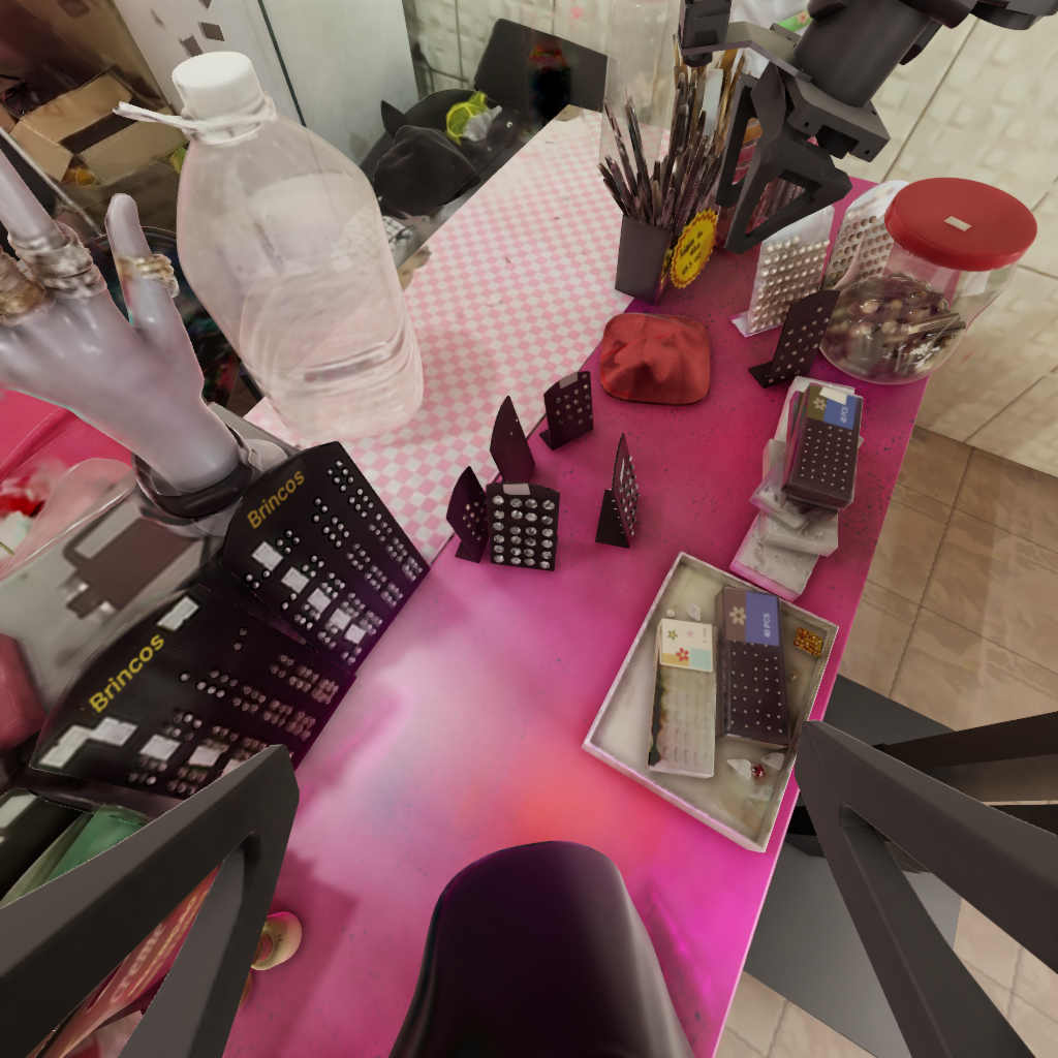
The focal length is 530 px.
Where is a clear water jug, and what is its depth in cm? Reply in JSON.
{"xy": [340, 363], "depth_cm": 47.5}
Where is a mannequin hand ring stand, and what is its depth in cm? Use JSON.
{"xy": [49, 338], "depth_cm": 23.5}
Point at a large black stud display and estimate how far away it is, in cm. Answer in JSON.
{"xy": [175, 665], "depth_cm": 31.5}
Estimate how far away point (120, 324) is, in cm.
25.7
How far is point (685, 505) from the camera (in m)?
0.526
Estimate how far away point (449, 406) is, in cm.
59.6
